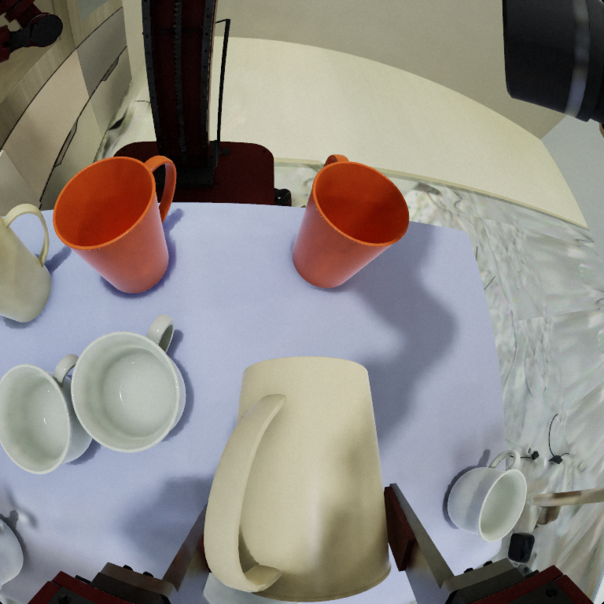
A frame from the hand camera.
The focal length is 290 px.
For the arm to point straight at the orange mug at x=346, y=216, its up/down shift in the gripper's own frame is 19.1 cm up.
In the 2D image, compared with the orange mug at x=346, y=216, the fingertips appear lower.
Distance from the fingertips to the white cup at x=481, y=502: 20.8 cm.
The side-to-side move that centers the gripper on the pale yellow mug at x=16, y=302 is 25.8 cm to the left.
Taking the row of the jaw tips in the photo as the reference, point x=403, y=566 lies below it.
